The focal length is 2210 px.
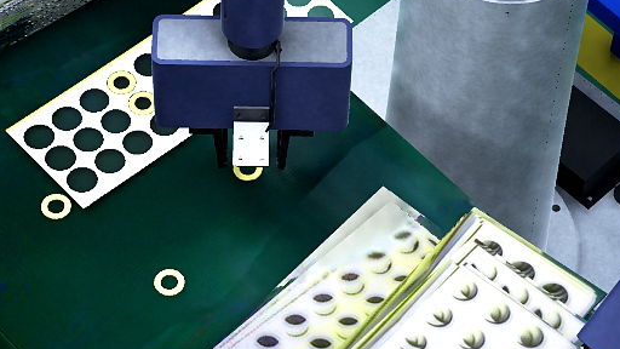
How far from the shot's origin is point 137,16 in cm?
188.4

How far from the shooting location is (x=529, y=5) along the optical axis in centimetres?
181.9

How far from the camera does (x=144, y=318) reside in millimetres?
1716

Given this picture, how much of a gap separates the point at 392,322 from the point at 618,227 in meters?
0.76

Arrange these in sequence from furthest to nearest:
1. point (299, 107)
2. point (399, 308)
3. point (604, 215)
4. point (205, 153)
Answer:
point (604, 215) > point (205, 153) > point (299, 107) > point (399, 308)

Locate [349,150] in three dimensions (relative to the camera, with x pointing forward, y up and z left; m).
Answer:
(1.811, 0.019, -0.032)

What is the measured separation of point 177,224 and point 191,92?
141 millimetres

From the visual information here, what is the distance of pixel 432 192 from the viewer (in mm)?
1790

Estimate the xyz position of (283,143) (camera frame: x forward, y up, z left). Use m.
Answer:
(1.744, 0.024, 0.021)

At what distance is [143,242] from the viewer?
1.75 m

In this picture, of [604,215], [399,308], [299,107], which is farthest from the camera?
[604,215]

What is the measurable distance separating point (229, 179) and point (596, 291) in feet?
1.12

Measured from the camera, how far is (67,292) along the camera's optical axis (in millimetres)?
1727

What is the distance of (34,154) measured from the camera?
1.79 m

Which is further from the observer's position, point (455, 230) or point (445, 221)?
point (445, 221)

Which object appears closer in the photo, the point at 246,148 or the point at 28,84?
the point at 246,148

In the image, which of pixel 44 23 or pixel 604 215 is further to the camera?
pixel 604 215

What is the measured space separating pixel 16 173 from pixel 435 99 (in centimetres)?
38.8

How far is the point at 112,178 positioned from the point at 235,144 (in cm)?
13.9

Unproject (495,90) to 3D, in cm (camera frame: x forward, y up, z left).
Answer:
(191.2, 7.3, -16.1)

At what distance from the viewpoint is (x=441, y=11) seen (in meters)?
1.85

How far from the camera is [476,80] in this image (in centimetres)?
190.3

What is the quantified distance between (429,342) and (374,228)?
21.4cm
